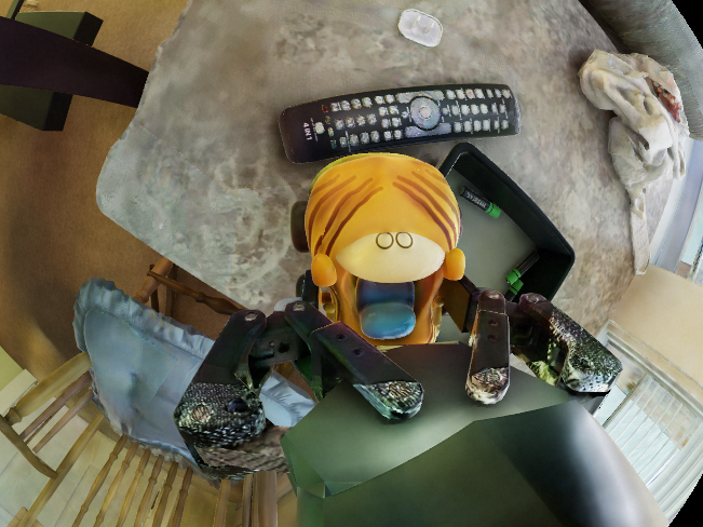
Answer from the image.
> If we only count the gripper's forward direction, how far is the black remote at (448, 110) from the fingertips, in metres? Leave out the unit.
0.086
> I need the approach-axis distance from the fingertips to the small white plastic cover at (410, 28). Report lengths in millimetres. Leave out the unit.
115
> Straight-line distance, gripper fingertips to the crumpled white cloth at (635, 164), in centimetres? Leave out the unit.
33.3
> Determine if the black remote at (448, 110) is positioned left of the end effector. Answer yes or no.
No.
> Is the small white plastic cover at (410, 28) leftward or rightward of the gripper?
right
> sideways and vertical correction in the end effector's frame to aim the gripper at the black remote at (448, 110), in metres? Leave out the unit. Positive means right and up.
(0.070, 0.104)
